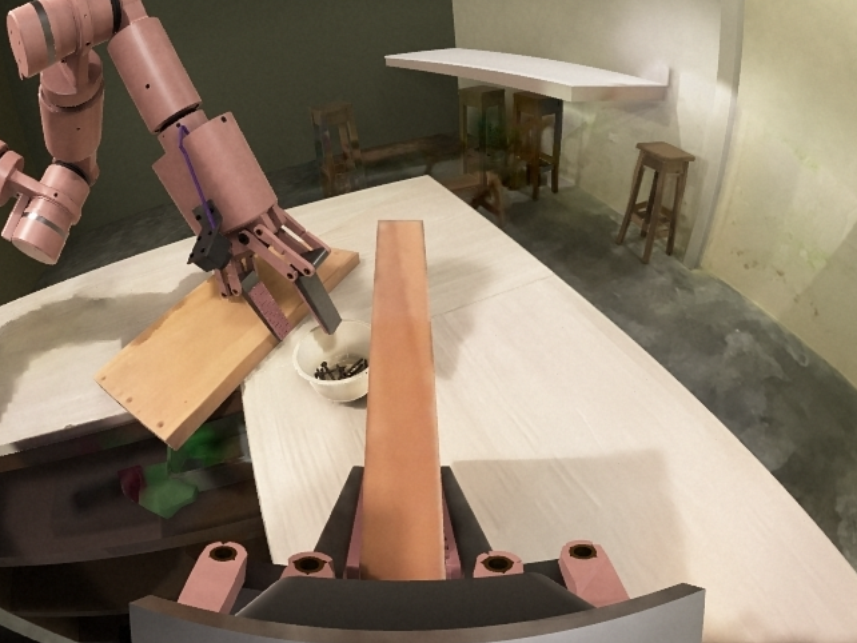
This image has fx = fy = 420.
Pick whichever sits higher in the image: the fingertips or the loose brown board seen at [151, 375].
In the image, the loose brown board seen at [151, 375] appears higher than the fingertips.

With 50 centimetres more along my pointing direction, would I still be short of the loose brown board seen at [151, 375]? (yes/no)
No.

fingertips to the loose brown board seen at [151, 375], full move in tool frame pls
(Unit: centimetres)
It's 28.8 centimetres left, 2.9 centimetres down and 29.4 centimetres forward in the gripper's frame.

